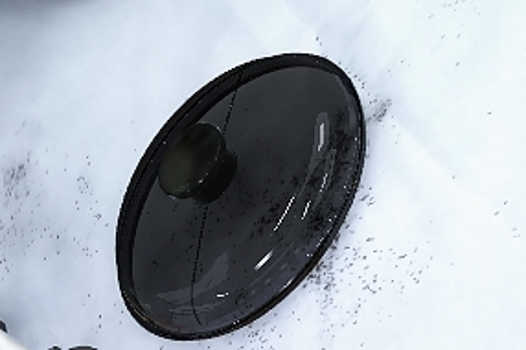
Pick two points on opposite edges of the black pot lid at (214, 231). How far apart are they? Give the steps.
Physical size ~ 12.3 cm
Opposite edges: (149, 331), (329, 60)
Size in the image = sqrt((329 - 149)**2 + (331 - 60)**2) = 325 px
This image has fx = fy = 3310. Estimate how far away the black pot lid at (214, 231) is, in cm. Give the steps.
Depth = focal length * physical size / size in the image = 3310 * 12.3 / 325 = 125.3 cm
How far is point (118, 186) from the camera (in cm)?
132.8
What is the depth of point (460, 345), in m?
1.140
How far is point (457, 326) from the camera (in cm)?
114.7
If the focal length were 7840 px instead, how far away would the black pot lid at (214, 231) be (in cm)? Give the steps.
Depth = focal length * physical size / size in the image = 7840 * 12.3 / 325 = 296.7 cm
